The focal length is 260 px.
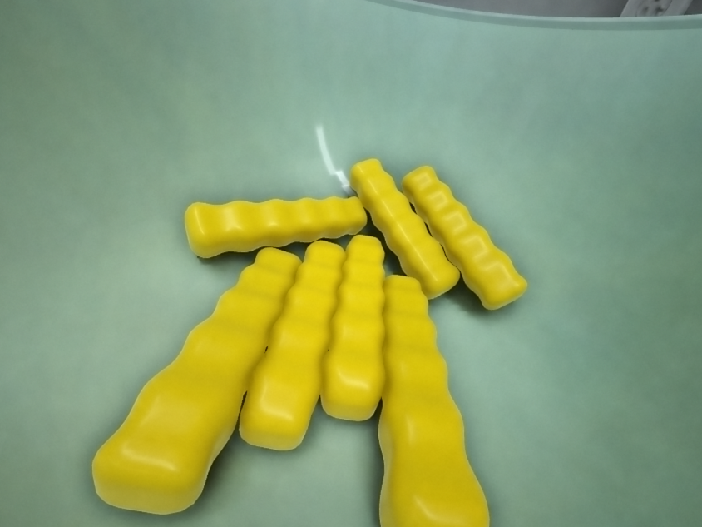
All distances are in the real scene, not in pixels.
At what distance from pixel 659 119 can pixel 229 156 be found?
0.387 ft

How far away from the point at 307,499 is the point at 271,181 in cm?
8.4

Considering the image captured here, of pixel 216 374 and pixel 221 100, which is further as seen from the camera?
pixel 221 100

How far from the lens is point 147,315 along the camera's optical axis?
0.182ft

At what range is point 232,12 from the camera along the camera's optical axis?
0.242ft

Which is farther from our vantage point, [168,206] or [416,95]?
[416,95]

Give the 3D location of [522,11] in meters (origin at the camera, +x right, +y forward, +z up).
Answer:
(0.315, 0.433, 0.460)

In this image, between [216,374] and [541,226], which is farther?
[541,226]

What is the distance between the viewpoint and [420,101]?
9.3 cm

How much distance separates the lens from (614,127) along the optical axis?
0.066 m

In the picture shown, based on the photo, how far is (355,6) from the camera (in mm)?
84

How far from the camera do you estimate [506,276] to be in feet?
0.210

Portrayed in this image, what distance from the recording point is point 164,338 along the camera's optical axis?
0.179ft

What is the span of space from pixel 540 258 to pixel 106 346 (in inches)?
4.11

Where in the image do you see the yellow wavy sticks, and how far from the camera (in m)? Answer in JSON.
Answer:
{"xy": [151, 476], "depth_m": 0.028}

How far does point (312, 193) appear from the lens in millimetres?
96

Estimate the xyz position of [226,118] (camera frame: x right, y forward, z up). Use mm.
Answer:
(-38, 80, 46)

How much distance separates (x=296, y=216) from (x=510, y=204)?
7.1cm
